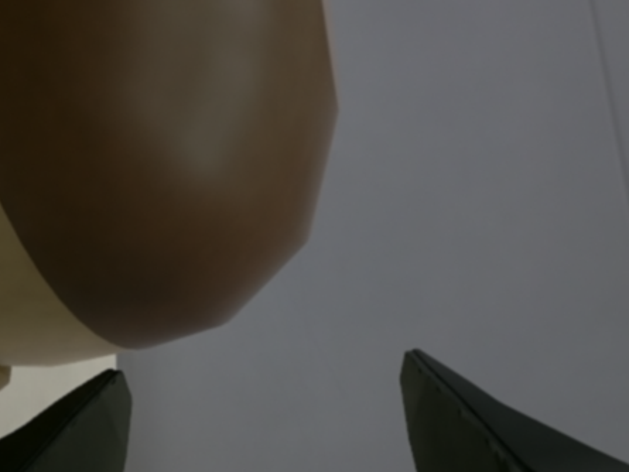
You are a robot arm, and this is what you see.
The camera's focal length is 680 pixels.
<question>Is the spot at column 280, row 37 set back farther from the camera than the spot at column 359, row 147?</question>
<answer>no</answer>
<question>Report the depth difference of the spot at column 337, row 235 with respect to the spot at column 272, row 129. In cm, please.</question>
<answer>41.1</answer>
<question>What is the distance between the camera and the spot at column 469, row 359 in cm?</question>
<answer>52.9</answer>
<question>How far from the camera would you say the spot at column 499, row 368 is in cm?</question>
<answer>52.5</answer>
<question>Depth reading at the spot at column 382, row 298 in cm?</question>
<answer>54.6</answer>
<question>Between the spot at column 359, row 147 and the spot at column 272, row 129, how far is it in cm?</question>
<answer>42.8</answer>
